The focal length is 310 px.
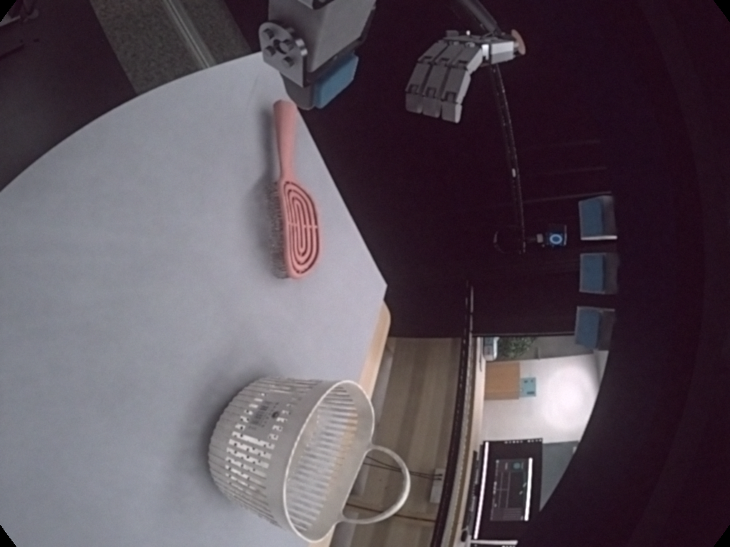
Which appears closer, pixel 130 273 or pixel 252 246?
pixel 130 273

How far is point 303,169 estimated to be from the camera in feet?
1.356

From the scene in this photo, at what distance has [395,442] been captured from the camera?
1426 millimetres

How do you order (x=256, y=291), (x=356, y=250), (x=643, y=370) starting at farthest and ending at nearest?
(x=356, y=250) → (x=256, y=291) → (x=643, y=370)

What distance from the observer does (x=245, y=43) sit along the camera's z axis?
1151mm

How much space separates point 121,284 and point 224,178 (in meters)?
0.154

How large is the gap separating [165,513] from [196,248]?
0.244 meters

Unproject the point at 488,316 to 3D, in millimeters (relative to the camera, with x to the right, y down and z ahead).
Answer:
(603, 210, 1398)

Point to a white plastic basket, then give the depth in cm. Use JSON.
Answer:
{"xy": [278, 473], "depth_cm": 17.9}

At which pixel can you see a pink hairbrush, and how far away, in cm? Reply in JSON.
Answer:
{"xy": [301, 222], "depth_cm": 34.1}

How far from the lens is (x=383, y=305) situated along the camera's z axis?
26.87 inches

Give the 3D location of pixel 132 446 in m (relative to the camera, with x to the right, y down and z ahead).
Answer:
(-0.179, 0.133, 0.160)

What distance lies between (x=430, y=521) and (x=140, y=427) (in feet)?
4.774

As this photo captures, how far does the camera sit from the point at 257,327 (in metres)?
0.310

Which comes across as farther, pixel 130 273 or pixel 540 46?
pixel 540 46

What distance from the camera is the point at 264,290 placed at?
32.7cm

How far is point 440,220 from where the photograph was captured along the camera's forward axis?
1.663 meters

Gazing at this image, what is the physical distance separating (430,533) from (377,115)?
1.955 metres

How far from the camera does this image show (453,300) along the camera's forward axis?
157.5cm
